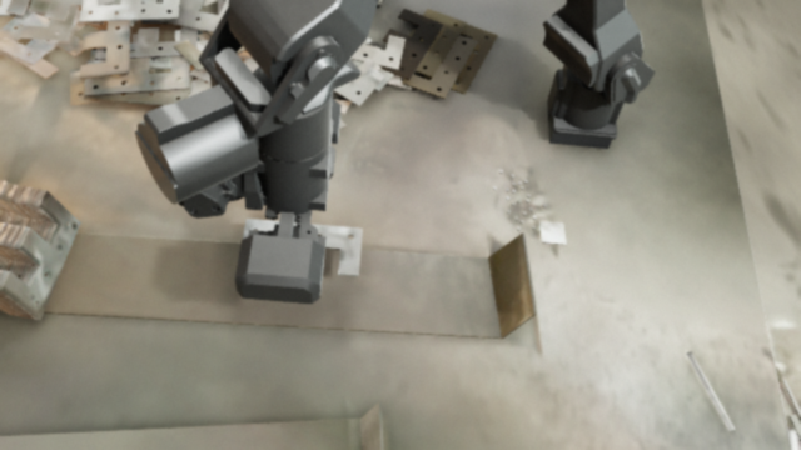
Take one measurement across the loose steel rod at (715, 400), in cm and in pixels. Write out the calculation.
Physical size ≈ 7.5 cm
Opposite edges: (688, 352), (732, 431)
Size in pixels = √((732 - 688)² + (431 - 352)²) = 90 px
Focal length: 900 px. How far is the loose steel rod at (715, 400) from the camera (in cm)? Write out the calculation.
Depth = focal length × physical size / size in pixels = 900 × 7.5 / 90 = 75.0 cm
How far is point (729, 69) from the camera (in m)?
1.02
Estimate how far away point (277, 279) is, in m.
0.64
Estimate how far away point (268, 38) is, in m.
0.54
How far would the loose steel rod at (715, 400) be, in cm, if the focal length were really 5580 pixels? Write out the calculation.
Depth = focal length × physical size / size in pixels = 5580 × 7.5 / 90 = 465.0 cm
